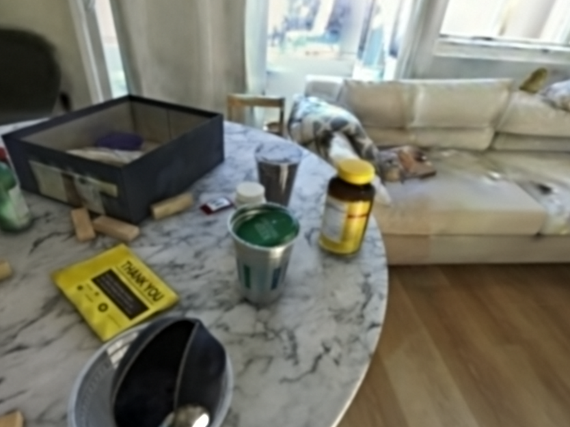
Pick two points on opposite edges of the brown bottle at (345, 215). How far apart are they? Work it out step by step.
Physical size ≈ 7.3 cm
Edge pixels: (323, 211), (368, 220)
Size in pixels = √((368 − 323)² + (220 − 211)²) = 46 px
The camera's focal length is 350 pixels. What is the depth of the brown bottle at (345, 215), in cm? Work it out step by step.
Distance = focal length × physical size ÷ size in pixels = 350 × 7.3 ÷ 46 = 55.5 cm
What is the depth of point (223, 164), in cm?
82.5
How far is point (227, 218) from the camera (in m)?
0.656
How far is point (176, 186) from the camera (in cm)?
69.0
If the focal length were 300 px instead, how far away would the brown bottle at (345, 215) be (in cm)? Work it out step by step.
Distance = focal length × physical size ÷ size in pixels = 300 × 7.3 ÷ 46 = 47.6 cm
